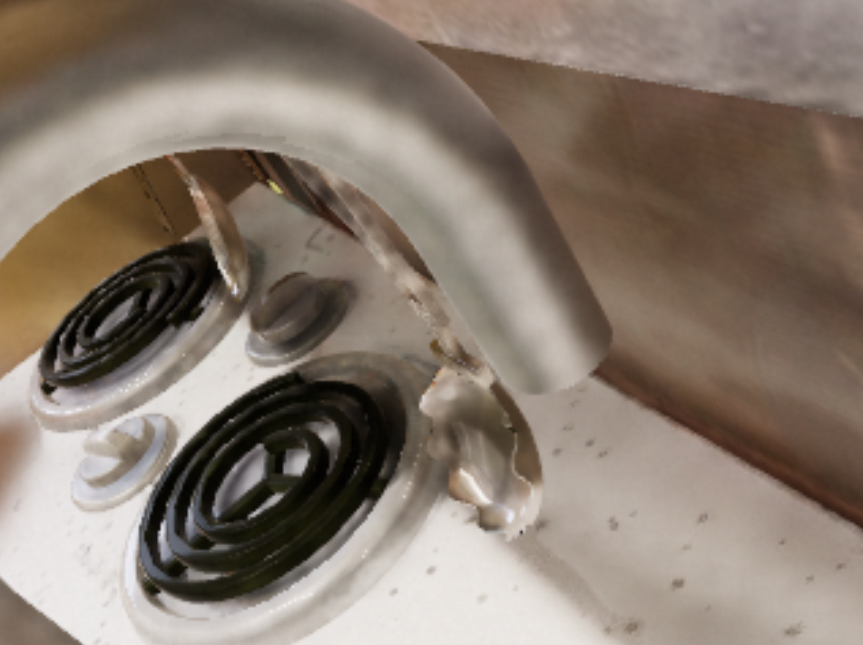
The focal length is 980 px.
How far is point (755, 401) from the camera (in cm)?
25.6
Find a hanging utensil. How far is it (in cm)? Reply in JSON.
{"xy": [224, 227], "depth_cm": 32.4}
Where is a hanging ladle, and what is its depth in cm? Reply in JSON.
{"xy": [477, 466], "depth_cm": 21.3}
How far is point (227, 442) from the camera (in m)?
0.371
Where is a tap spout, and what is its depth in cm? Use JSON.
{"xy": [134, 72], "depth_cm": 9.1}
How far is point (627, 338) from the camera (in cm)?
29.8
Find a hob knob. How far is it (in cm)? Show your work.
Position in the image: (107, 458)
Endpoints: (81, 480), (143, 418)
Apparent size = sqrt((143 - 81)^2 + (480 - 418)^2) = 88 px
Physical size ≈ 3.5 cm
Depth = focal length * physical size / apparent size = 980 * 3.5 / 88 = 39.0 cm
